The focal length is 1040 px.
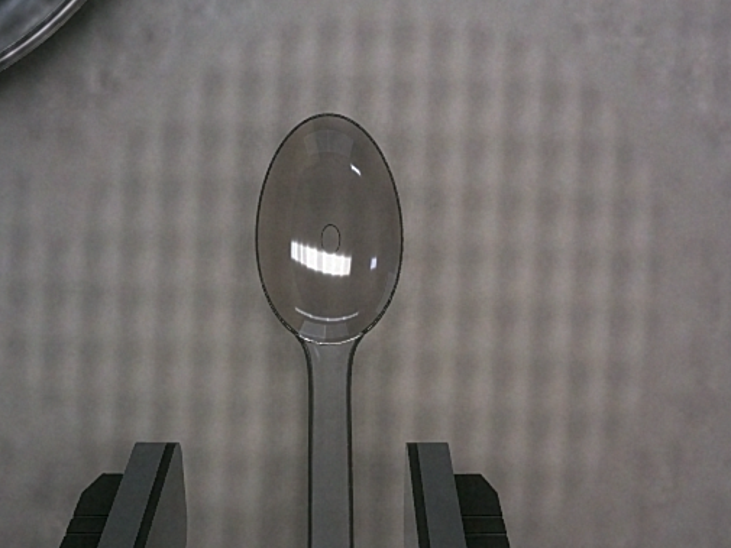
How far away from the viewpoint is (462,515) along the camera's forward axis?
15.7 cm

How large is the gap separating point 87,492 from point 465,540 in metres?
0.059

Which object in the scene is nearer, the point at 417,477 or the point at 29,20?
the point at 417,477

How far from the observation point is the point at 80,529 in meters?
0.153

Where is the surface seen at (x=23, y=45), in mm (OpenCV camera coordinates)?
(-67, -45, 201)

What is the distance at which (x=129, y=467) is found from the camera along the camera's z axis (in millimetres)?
160

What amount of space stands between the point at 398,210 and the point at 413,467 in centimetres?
6.5

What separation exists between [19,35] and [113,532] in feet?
0.367

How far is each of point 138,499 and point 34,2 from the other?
11.3 centimetres

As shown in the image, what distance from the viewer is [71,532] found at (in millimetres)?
152

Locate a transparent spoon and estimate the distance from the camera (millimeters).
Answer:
(343,203), 216 millimeters

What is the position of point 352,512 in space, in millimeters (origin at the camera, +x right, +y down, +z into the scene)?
(-3, 49, 214)

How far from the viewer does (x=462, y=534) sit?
0.481 feet

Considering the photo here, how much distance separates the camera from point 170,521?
16.2 centimetres

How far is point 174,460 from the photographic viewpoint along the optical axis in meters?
0.165

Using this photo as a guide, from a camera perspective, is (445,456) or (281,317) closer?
(445,456)

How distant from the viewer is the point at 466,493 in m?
0.161
